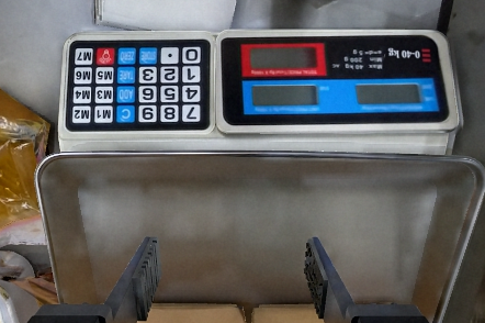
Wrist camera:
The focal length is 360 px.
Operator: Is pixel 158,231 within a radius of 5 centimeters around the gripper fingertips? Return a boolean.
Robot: false
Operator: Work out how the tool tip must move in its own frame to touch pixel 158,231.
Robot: left by 6.4 centimeters; down by 3.7 centimeters; forward by 9.9 centimeters
